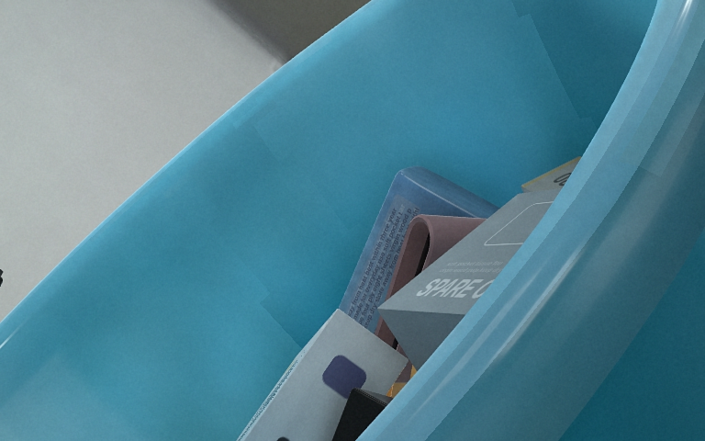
measured depth of the surface at (550, 265) - 12.1cm
real distance the surface at (352, 267) to the surface at (79, 298) - 9.9cm
the surface at (79, 298) depth from viewpoint - 38.5cm
the surface at (669, 106) camera depth - 13.4cm
the surface at (297, 120) z-depth - 37.8cm
the surface at (352, 267) camera depth - 38.6cm
viewer distance to the surface at (201, 344) - 38.9cm
